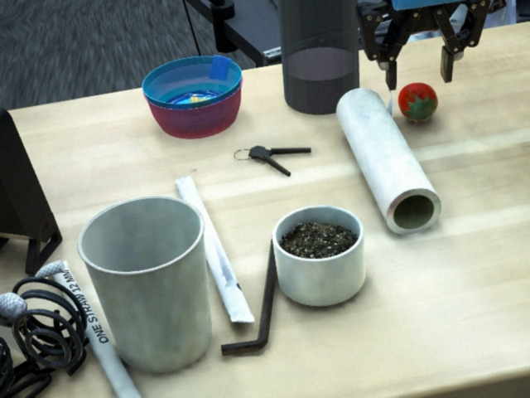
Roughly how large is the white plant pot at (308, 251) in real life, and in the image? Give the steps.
Physical span: about 9.3 cm
Opposite edges: (317, 205), (320, 305)
Apparent span = sqrt((320 - 317)^2 + (305 - 205)^2) = 100 px
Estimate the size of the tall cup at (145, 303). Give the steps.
Physical span: about 14.4 cm
Opposite edges: (137, 197), (151, 373)
Apparent span = sqrt((151 - 137)^2 + (373 - 197)^2) = 177 px
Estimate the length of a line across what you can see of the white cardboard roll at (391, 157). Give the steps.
Physical span: about 5.3 cm
Opposite edges: (362, 171), (410, 149)
Apparent span = sqrt((410 - 362)^2 + (171 - 149)^2) = 53 px
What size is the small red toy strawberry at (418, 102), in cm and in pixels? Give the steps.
Physical span: about 4.4 cm
Opposite edges: (398, 102), (438, 102)
Apparent span = 438 - 398 = 40 px
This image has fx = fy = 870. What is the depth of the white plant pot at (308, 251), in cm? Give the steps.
Depth = focal length * physical span / apparent span = 870 * 9.3 / 100 = 80.9 cm
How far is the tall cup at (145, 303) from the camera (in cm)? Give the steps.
Depth = focal length * physical span / apparent span = 870 * 14.4 / 177 = 70.8 cm
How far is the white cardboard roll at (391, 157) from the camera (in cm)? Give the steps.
Depth = focal length * physical span / apparent span = 870 * 5.3 / 53 = 87.0 cm
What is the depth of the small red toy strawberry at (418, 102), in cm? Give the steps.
Depth = focal length * physical span / apparent span = 870 * 4.4 / 40 = 95.7 cm
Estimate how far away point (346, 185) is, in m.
0.908
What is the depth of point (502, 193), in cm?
86.8
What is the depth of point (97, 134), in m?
1.051
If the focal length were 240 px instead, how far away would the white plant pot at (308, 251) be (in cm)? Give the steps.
Depth = focal length * physical span / apparent span = 240 * 9.3 / 100 = 22.3 cm
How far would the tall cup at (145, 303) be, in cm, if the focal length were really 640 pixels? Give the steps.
Depth = focal length * physical span / apparent span = 640 * 14.4 / 177 = 52.1 cm
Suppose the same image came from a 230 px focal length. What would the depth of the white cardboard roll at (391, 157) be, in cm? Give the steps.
Depth = focal length * physical span / apparent span = 230 * 5.3 / 53 = 23.0 cm
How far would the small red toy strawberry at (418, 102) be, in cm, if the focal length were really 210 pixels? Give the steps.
Depth = focal length * physical span / apparent span = 210 * 4.4 / 40 = 23.1 cm
